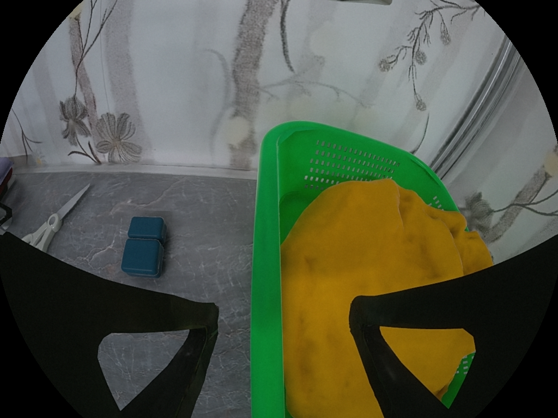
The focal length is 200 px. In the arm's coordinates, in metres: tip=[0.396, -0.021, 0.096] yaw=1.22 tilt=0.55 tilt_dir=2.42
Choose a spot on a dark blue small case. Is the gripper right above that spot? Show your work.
Dark blue small case: at (151, 239)
Where the gripper would land: (276, 326)
Offset right in the image ≈ -0.110 m
Offset up in the image ≈ 0.071 m
Image right, in the arm's axes = (cos(yaw), sin(yaw)) = (cos(1.22), sin(1.22)) = (0.344, 0.939)
Image up, in the arm's axes = (-sin(yaw), cos(yaw)) = (-0.939, 0.344)
Move = offset right * image right + offset up * image up = -0.110 * (0.344, 0.939) + 0.071 * (-0.939, 0.344) = (-0.105, -0.079) m
Goal = tip + move = (0.396, -0.021) + (-0.105, -0.079) = (0.291, -0.100) m
Length of the move = sqrt((-0.105)^2 + (-0.079)^2) = 0.131 m
Lined up (within 0.02 m)? 0.131 >= 0.02, so no
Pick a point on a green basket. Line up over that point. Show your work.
Green basket: at (287, 191)
Where the gripper would land: (276, 326)
Offset right in the image ≈ 0.032 m
Offset up in the image ≈ 0.166 m
Image right, in the arm's axes = (cos(yaw), sin(yaw)) = (cos(1.22), sin(1.22)) = (0.344, 0.939)
Image up, in the arm's axes = (-sin(yaw), cos(yaw)) = (-0.939, 0.344)
Move = offset right * image right + offset up * image up = 0.032 * (0.344, 0.939) + 0.166 * (-0.939, 0.344) = (-0.145, 0.087) m
Goal = tip + move = (0.396, -0.021) + (-0.145, 0.087) = (0.251, 0.066) m
Length of the move = sqrt((-0.145)^2 + 0.087^2) = 0.169 m
Lined up before moving (within 0.02 m)? 0.169 >= 0.02, so no
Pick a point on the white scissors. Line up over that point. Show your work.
White scissors: at (55, 227)
Where the gripper would land: (276, 326)
Offset right in the image ≈ -0.285 m
Offset up in the image ≈ 0.061 m
Image right, in the arm's axes = (cos(yaw), sin(yaw)) = (cos(1.22), sin(1.22)) = (0.344, 0.939)
Image up, in the arm's axes = (-sin(yaw), cos(yaw)) = (-0.939, 0.344)
Move = offset right * image right + offset up * image up = -0.285 * (0.344, 0.939) + 0.061 * (-0.939, 0.344) = (-0.155, -0.247) m
Goal = tip + move = (0.396, -0.021) + (-0.155, -0.247) = (0.241, -0.268) m
Length of the move = sqrt((-0.155)^2 + (-0.247)^2) = 0.292 m
Lined up before moving (within 0.02 m)? 0.292 >= 0.02, so no
